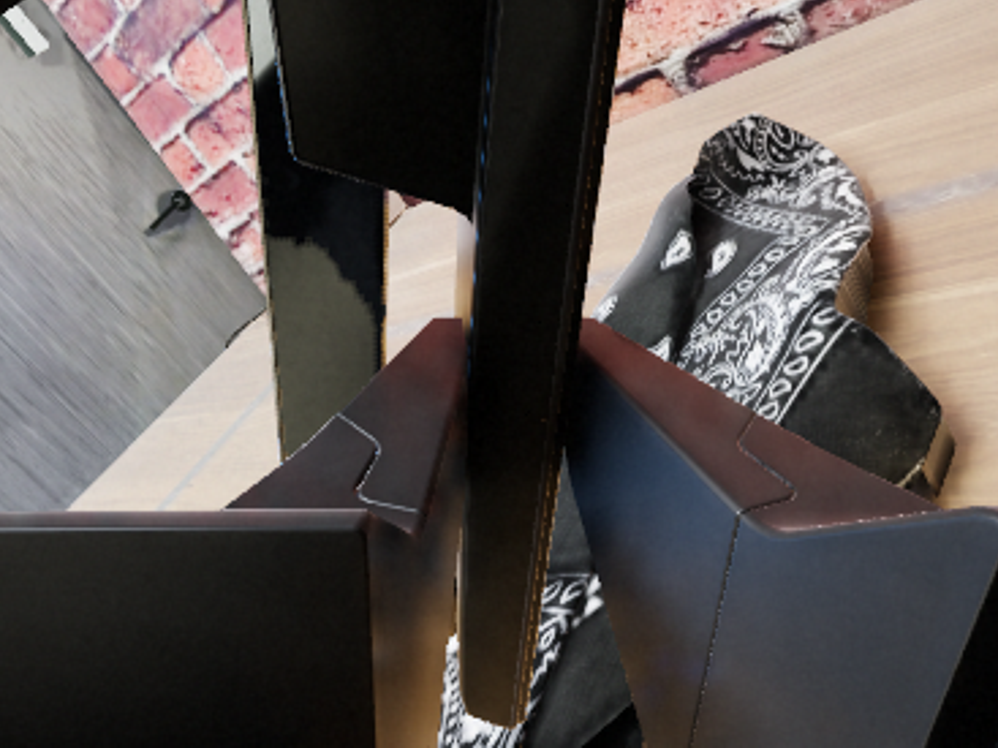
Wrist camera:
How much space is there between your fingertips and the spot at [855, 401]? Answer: 21.2 cm.
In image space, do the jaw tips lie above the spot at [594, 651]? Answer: Yes.
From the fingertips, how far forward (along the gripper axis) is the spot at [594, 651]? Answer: 9.8 cm.
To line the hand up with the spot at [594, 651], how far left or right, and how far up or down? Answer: 4.5 cm right, 16.9 cm down.
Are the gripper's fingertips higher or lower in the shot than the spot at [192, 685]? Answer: Higher.
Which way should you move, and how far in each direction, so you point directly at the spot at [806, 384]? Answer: 12.2 cm right, 9.7 cm down.
